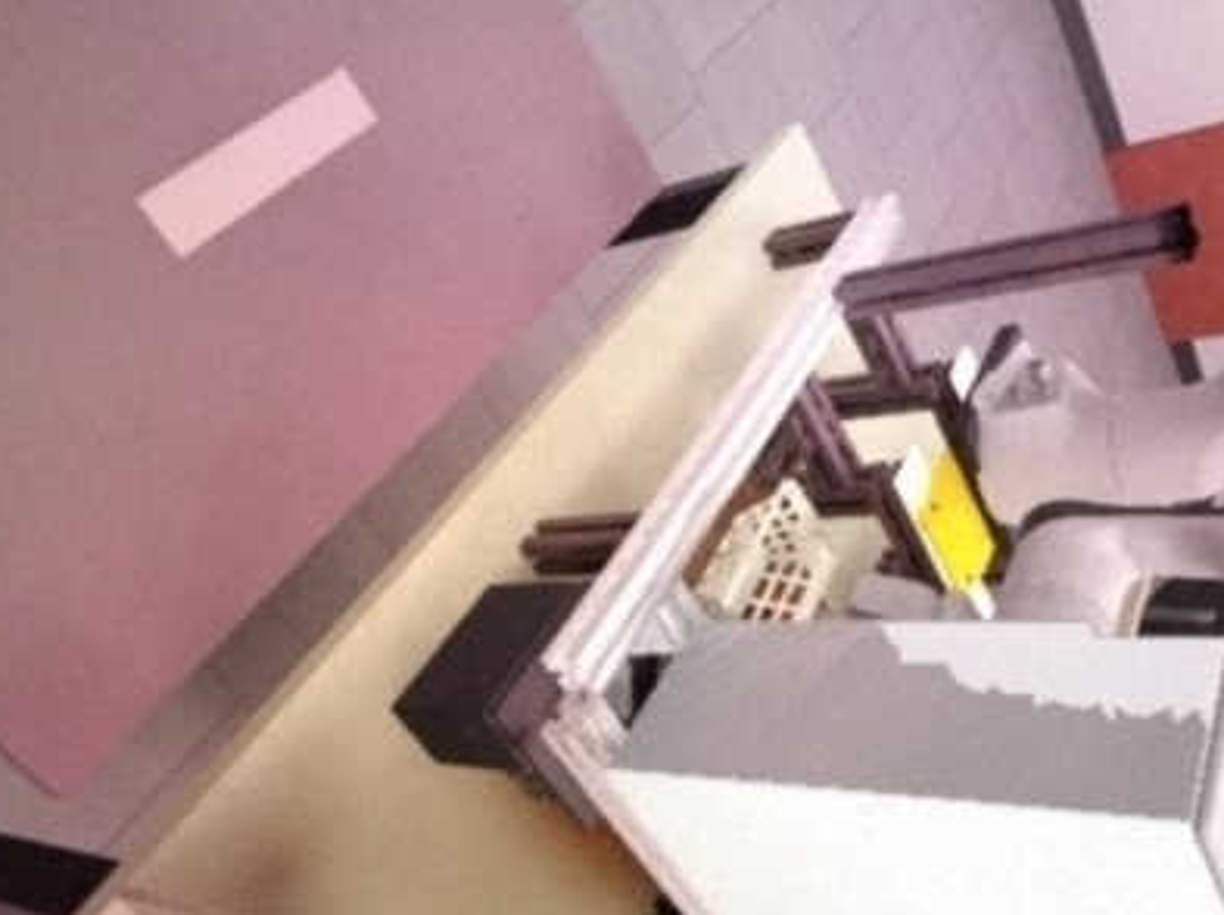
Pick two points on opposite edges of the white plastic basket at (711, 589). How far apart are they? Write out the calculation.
Real span: about 10.1 cm
Opposite edges: (726, 537), (821, 590)
Span in pixels = sqrt((821 - 726)^2 + (590 - 537)^2) = 109 px
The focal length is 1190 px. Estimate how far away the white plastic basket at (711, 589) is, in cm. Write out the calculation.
Depth = focal length * real span / span in pixels = 1190 * 10.1 / 109 = 110.3 cm
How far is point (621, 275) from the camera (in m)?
2.29
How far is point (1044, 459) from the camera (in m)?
1.20
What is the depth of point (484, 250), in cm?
105.5
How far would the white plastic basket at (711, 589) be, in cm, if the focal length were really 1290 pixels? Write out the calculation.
Depth = focal length * real span / span in pixels = 1290 * 10.1 / 109 = 119.5 cm
